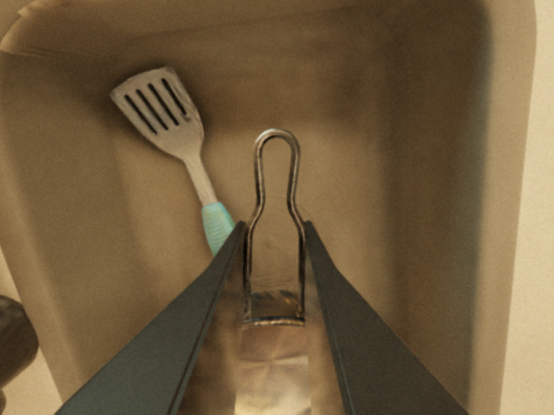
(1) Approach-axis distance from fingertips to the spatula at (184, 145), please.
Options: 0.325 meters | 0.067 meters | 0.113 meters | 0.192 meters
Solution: 0.067 meters
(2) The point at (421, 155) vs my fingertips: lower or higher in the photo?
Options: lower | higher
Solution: higher
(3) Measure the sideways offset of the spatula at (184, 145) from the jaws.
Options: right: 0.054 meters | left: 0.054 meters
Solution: left: 0.054 meters
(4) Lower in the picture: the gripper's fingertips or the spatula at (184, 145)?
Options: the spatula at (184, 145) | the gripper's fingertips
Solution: the gripper's fingertips
